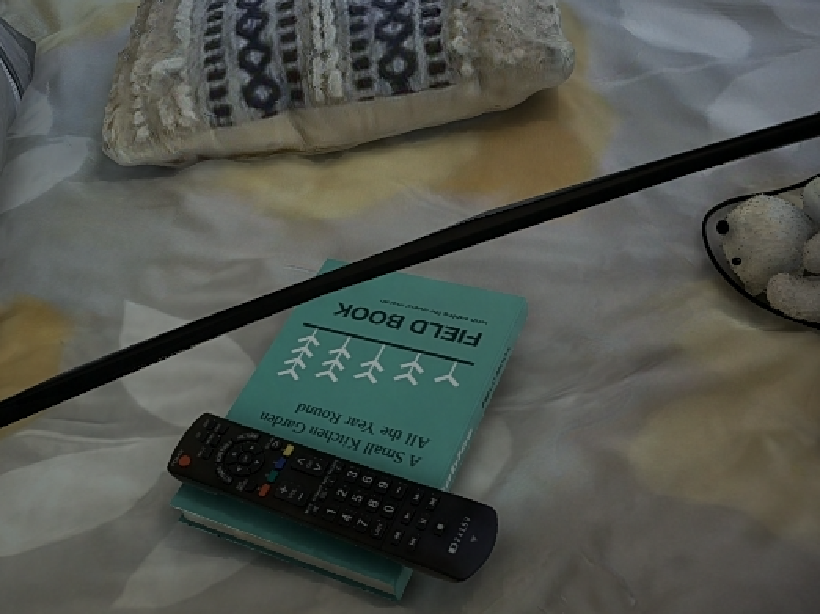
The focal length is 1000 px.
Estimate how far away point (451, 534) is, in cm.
56.9
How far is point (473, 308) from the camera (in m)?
0.718
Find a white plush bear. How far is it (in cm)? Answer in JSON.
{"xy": [750, 244], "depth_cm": 70.2}
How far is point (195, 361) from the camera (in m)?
0.803
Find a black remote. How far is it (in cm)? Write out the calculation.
Position in the image: (362, 493)
Edges: (176, 446), (491, 551)
Size in the image = √((491 − 176)² + (551 − 446)²) = 332 px
Actual size ≈ 21.3 cm
Depth = focal length × actual size / size in the image = 1000 × 21.3 / 332 = 64.2 cm
